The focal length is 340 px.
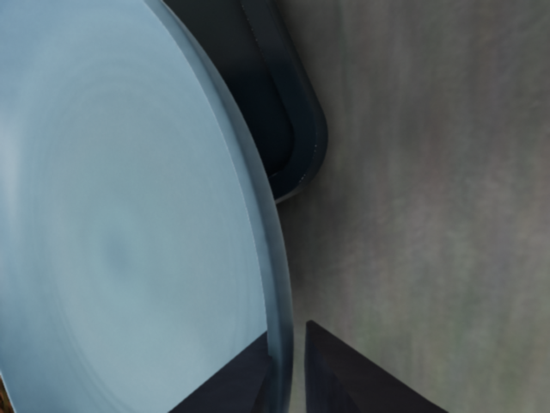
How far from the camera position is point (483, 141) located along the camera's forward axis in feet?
0.34

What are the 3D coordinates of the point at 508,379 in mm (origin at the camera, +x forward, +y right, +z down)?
(109, 75, 55)

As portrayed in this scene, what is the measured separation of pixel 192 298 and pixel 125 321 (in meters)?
0.05

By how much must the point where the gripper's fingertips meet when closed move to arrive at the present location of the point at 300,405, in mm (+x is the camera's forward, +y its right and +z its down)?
(79, 11, 60)

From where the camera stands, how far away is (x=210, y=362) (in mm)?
112

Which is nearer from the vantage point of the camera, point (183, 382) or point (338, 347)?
point (338, 347)

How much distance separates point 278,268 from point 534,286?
0.284ft

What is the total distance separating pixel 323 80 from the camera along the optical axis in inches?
5.13

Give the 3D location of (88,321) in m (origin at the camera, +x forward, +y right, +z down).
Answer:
(0.163, -0.090, 0.055)

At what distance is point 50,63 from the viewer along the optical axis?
0.14m

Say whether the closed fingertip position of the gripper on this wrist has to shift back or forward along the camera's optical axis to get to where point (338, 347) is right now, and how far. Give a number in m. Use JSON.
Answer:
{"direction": "back", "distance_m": 0.018}

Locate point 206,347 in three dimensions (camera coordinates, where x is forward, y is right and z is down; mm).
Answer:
(113, -23, 47)

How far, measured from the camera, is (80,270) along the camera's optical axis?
0.16 metres

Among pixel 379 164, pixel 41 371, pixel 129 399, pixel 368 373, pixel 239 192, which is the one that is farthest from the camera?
pixel 41 371

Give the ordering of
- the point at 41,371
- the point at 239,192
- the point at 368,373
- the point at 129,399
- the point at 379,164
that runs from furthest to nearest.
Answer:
the point at 41,371 > the point at 129,399 > the point at 379,164 > the point at 239,192 > the point at 368,373

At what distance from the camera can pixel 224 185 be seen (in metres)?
0.10

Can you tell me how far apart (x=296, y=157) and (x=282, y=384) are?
0.09m

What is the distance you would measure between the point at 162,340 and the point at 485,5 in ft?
0.50

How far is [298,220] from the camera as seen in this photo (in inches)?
5.71

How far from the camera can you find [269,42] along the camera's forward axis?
0.430 feet

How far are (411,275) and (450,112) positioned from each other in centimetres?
5.7

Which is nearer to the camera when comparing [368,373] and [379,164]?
[368,373]

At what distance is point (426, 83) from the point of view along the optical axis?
0.11 metres

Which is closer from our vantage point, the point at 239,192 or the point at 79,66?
the point at 239,192

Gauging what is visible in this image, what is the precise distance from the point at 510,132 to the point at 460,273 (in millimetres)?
46

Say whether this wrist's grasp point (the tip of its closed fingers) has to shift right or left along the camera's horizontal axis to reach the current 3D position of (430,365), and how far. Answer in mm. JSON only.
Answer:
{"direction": "right", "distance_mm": 55}

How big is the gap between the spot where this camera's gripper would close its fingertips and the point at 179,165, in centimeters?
6.4
